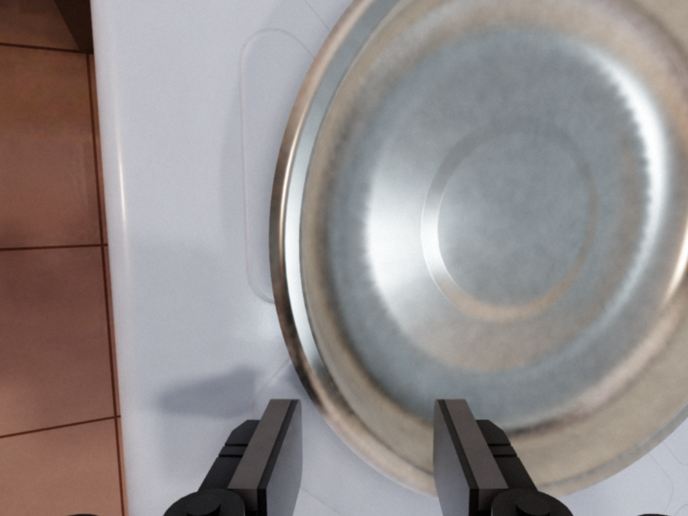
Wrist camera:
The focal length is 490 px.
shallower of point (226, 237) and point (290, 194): Point (290, 194).
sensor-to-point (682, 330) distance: 170 millimeters.
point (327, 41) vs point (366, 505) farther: Point (366, 505).
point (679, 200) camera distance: 171 millimeters.
